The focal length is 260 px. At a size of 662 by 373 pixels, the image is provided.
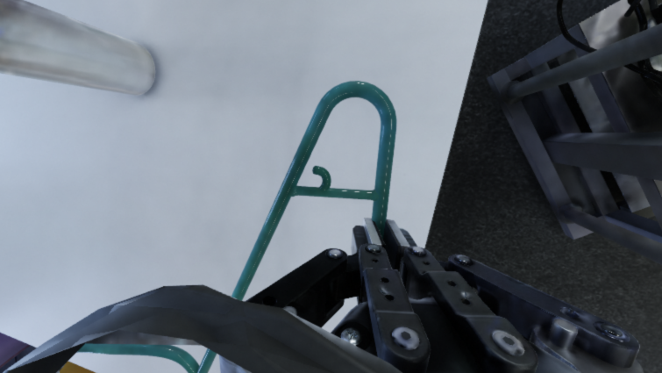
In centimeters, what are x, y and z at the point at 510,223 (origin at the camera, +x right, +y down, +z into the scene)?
(66.3, 13.5, 96.3)

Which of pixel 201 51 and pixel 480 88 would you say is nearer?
pixel 201 51

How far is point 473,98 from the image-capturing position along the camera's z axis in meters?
0.918

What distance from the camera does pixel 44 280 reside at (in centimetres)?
48.2

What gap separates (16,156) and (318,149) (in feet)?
1.733

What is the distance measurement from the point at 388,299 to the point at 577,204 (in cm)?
107.2

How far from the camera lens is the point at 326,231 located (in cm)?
33.8

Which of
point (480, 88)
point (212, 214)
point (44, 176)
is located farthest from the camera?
point (480, 88)

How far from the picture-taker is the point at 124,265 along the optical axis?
0.429 metres

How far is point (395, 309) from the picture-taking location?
0.076 meters

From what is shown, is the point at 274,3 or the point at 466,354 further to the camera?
the point at 274,3

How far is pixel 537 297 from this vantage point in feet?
0.308

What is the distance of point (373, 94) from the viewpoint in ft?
0.449

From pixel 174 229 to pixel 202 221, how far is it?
0.053 meters

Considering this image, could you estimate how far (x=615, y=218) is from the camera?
784 millimetres

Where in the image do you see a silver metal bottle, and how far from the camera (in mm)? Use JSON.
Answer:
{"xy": [96, 52], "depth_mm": 278}

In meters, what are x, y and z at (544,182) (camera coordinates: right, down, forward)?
(0.692, -0.014, 0.848)

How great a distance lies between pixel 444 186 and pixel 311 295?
39.40 inches

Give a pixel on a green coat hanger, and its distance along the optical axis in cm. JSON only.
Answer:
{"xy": [333, 96], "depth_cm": 13.7}
